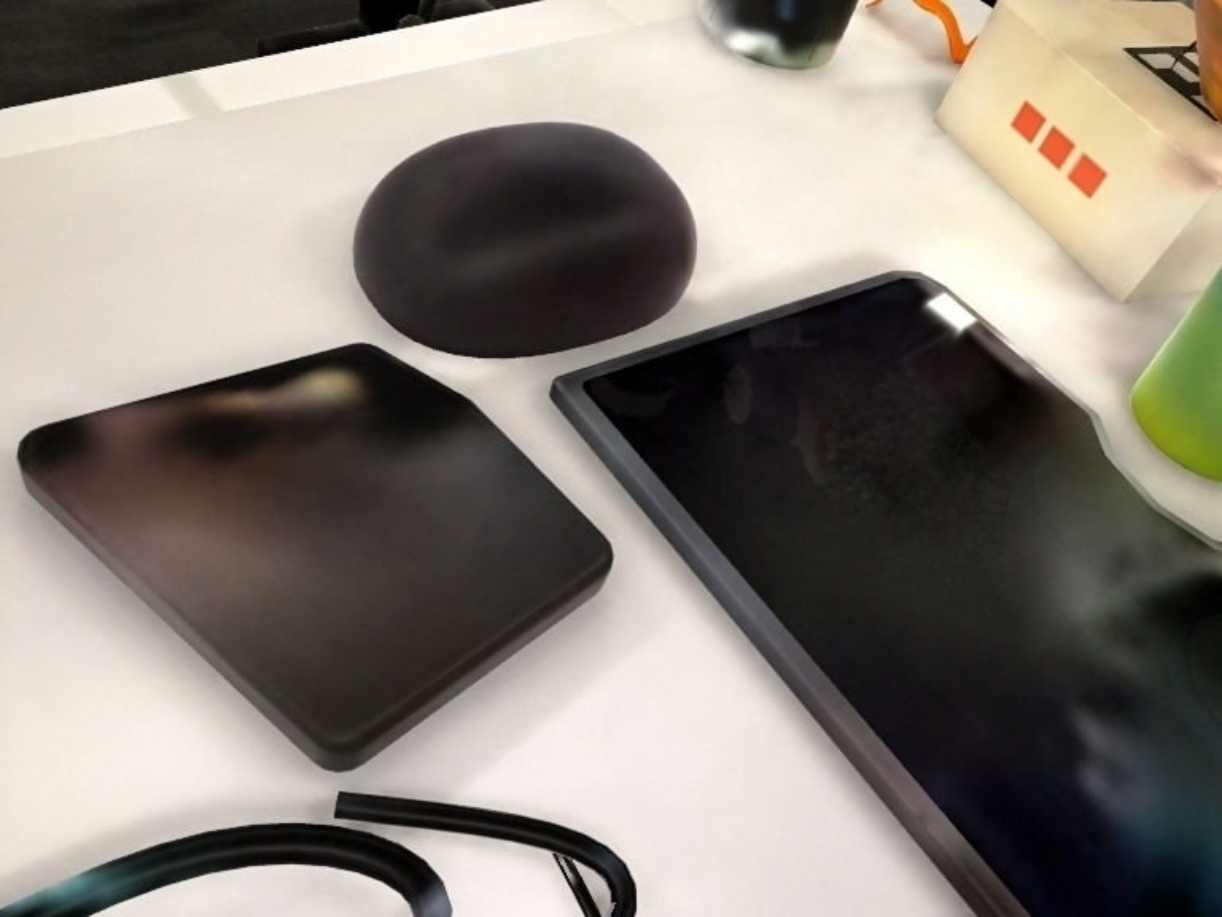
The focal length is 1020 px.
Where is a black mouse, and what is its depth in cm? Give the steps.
Pixel: (544, 274)
Edges: (353, 268), (691, 212)
Span in the image = √((691 − 353)² + (268 − 212)²) = 343 px
True span ≈ 10.8 cm
Distance from the camera = focal length × true span ÷ span in the image = 1020 × 10.8 ÷ 343 = 32.1 cm
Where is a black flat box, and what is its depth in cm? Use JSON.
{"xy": [306, 562], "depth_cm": 22.6}
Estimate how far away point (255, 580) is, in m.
0.220
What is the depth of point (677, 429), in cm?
29.3
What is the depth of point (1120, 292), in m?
0.417
